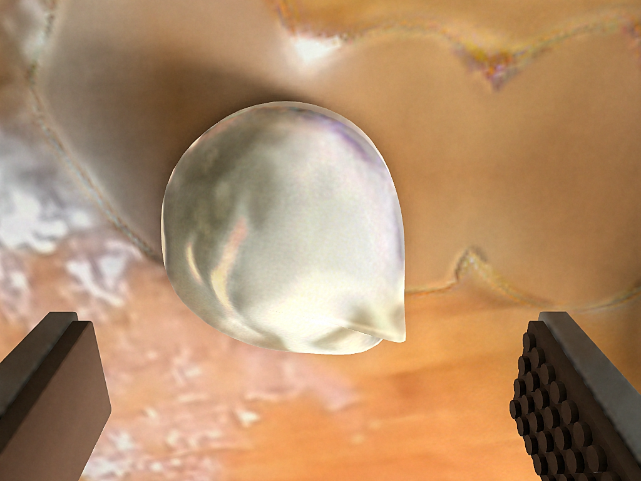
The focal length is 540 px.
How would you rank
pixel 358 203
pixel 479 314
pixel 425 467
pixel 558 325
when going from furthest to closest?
1. pixel 425 467
2. pixel 479 314
3. pixel 358 203
4. pixel 558 325

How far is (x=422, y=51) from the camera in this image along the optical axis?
0.131m

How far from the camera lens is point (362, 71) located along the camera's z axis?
133mm

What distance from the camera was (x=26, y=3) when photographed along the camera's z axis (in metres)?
0.126

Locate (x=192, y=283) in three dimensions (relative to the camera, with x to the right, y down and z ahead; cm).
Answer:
(-3.0, 1.0, 12.5)

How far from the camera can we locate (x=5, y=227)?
0.151 meters

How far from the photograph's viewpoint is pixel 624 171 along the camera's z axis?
0.475 feet

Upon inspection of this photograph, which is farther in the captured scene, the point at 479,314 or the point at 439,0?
the point at 479,314

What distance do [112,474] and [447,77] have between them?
175 mm

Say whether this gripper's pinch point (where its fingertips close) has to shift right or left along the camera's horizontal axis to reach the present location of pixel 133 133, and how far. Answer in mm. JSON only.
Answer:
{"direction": "left", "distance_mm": 47}

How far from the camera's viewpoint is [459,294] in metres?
0.161

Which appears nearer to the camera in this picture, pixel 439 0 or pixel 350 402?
pixel 439 0

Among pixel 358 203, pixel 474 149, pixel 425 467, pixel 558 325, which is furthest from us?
pixel 425 467

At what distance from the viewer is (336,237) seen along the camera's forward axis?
115mm

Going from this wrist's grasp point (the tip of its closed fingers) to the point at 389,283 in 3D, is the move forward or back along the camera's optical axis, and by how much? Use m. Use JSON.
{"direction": "forward", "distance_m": 0.020}

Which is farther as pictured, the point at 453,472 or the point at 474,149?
the point at 453,472

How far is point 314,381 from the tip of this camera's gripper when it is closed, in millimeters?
78

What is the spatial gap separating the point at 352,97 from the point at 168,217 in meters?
0.055

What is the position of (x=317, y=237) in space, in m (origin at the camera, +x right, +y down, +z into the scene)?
(-0.001, -0.001, 0.114)

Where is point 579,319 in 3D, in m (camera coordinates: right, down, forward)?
(0.079, 0.024, 0.165)

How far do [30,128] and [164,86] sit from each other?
0.123 ft

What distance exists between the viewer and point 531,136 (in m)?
0.140

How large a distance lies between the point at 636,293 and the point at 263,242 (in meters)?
0.118

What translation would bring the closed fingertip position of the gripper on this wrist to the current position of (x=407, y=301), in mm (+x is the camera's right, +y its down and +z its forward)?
(28, 1, 59)

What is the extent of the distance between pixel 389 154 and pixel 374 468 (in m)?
0.116

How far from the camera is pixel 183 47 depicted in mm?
131
